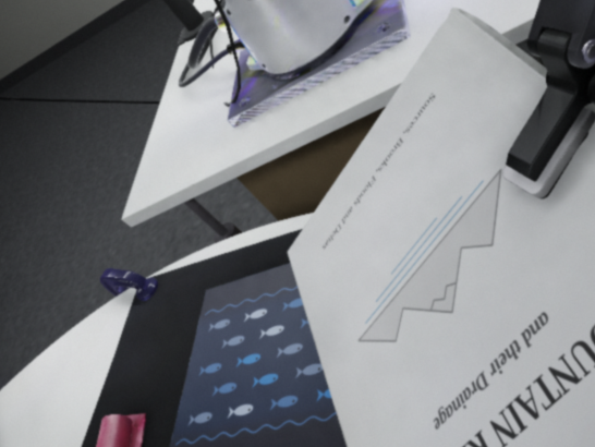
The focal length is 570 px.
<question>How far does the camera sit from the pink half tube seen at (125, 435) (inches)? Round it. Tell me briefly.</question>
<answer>The distance between the lens and the pink half tube seen at (125, 435) is 21 in.</answer>
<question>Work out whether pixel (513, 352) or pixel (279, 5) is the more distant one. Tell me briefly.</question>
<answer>From the camera's viewpoint, the farther of pixel (513, 352) and pixel (279, 5) is pixel (279, 5).</answer>
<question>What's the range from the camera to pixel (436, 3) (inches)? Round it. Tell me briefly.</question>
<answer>Measured from the camera, pixel (436, 3) is 26 in away.</answer>
